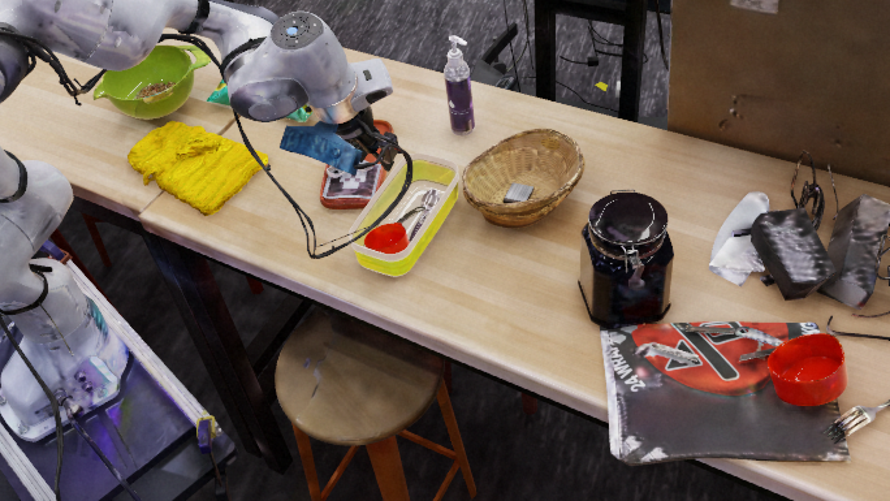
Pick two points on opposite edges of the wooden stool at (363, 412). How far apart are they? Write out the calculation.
Real size ≈ 32.7 cm
Edge pixels: (294, 430), (447, 392)
Apparent size = sqrt((447 - 294)^2 + (430 - 392)^2) = 158 px
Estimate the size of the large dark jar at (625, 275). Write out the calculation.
Real size ≈ 20.9 cm
Edge pixels: (622, 327), (630, 190)
Apparent size = sqrt((630 - 622)^2 + (327 - 190)^2) = 137 px
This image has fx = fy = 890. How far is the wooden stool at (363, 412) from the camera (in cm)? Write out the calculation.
Distance = focal length * real size / apparent size = 890 * 32.7 / 158 = 184.2 cm
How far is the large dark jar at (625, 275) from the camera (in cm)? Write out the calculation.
Distance = focal length * real size / apparent size = 890 * 20.9 / 137 = 135.8 cm
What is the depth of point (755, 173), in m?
1.536
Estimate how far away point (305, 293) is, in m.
1.528
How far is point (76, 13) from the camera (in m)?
1.064
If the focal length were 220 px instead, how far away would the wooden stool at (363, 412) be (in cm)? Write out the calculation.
Distance = focal length * real size / apparent size = 220 * 32.7 / 158 = 45.5 cm
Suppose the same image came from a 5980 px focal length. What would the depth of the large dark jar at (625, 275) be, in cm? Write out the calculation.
Distance = focal length * real size / apparent size = 5980 * 20.9 / 137 = 912.3 cm
